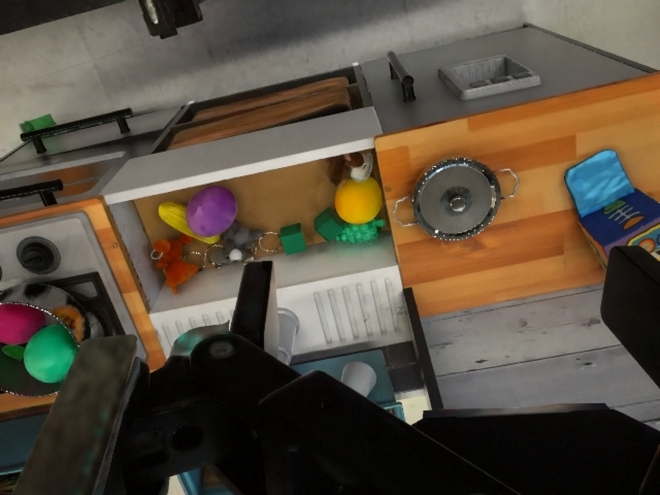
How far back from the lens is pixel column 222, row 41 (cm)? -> 118.9
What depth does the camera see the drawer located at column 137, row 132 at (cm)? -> 106.6
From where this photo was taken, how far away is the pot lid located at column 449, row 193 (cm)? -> 68.2
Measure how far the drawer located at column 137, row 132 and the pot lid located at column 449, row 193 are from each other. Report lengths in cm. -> 62.1
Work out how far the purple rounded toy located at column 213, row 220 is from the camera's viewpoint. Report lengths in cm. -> 76.2
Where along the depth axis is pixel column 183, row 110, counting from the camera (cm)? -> 116.4
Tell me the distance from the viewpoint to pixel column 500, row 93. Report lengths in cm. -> 77.7
